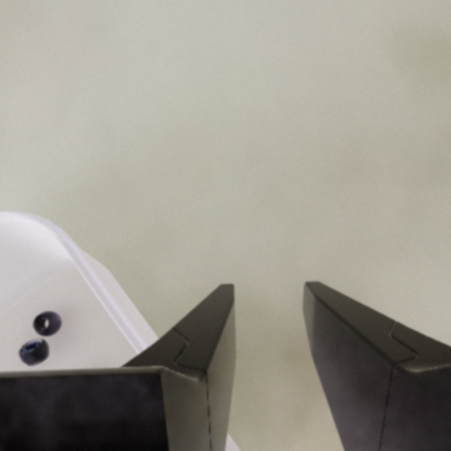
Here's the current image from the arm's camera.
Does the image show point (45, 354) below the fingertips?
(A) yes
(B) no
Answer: (A)
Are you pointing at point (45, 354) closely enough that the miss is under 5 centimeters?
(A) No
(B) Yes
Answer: (A)
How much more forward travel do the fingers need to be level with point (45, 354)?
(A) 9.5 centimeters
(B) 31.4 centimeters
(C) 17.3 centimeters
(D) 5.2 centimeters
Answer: (D)
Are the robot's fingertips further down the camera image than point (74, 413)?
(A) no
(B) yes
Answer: (A)
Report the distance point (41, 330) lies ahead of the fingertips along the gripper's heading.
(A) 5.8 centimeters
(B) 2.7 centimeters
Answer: (A)
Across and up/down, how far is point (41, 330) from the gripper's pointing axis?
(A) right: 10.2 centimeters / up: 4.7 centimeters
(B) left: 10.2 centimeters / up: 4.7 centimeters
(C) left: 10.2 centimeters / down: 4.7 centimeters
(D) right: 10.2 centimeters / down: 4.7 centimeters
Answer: (C)
